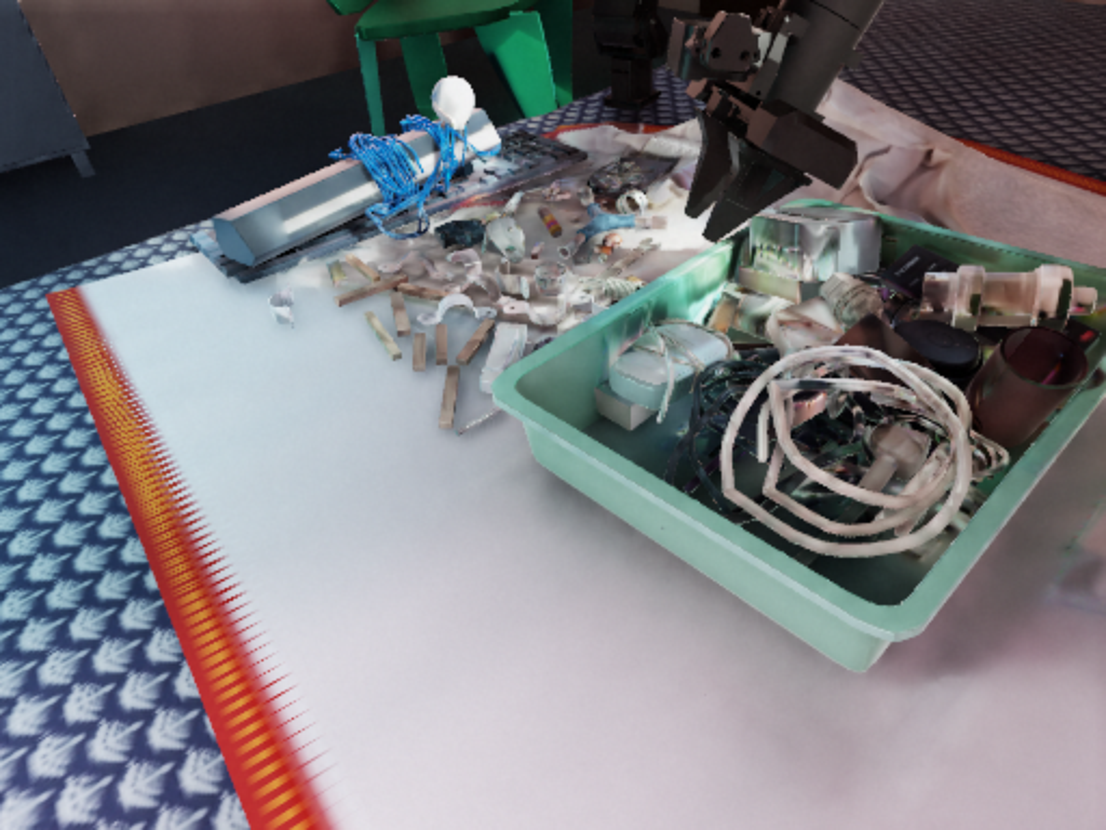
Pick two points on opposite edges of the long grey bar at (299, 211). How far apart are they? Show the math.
Physical size ≈ 16.4 cm
Opposite edges: (220, 247), (373, 178)
Size in pixels = √((373 - 220)² + (247 - 178)²) = 168 px
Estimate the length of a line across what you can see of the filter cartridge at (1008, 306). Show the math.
Physical size ≈ 3.6 cm
Opposite edges: (1008, 272), (1008, 326)
Size in pixels = 326 - 272 = 54 px
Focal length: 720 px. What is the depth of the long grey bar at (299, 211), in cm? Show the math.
Depth = focal length × physical size / size in pixels = 720 × 16.4 / 168 = 70.3 cm
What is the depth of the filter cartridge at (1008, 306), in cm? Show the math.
Depth = focal length × physical size / size in pixels = 720 × 3.6 / 54 = 48.0 cm
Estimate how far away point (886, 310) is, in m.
0.549
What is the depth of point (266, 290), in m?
0.697
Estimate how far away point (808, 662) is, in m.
0.380
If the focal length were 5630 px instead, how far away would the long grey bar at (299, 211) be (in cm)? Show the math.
Depth = focal length × physical size / size in pixels = 5630 × 16.4 / 168 = 549.6 cm
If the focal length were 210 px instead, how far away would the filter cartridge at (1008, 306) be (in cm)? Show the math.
Depth = focal length × physical size / size in pixels = 210 × 3.6 / 54 = 14.0 cm
